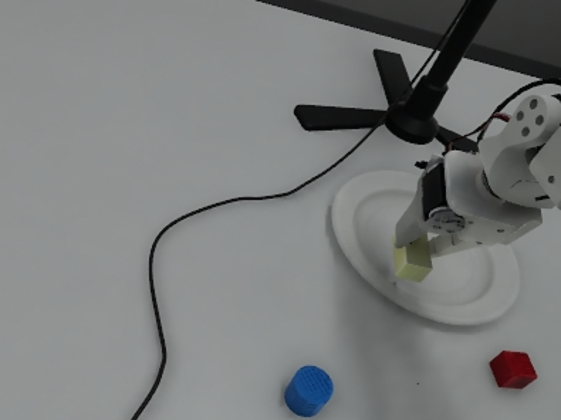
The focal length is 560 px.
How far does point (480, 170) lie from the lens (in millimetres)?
367

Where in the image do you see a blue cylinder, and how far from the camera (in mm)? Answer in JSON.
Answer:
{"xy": [316, 382], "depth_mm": 365}

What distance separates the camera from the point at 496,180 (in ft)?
1.079

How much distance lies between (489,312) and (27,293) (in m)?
0.352

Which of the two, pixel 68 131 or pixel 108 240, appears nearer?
pixel 108 240

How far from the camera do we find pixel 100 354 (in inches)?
13.90

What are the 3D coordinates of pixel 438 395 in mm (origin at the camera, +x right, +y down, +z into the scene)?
(110, 131, 415)

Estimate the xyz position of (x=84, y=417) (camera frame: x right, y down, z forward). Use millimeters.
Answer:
(-117, 124, 324)

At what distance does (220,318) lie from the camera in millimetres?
400

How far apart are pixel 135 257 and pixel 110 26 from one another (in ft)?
1.083

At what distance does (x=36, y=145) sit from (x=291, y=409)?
11.77 inches

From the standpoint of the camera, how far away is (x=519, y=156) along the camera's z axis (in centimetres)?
31.8

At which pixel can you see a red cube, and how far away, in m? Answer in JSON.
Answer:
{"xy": [516, 363], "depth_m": 0.430}

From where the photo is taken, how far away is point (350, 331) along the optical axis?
1.406 ft

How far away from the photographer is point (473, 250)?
1.747ft

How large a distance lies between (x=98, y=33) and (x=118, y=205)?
0.850 ft

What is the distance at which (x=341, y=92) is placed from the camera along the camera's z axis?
65.6cm

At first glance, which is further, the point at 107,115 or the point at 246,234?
the point at 107,115

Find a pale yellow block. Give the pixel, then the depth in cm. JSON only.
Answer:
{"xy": [421, 264], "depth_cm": 42.1}

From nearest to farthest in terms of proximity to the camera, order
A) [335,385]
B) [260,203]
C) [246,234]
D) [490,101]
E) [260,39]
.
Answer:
[335,385], [246,234], [260,203], [260,39], [490,101]
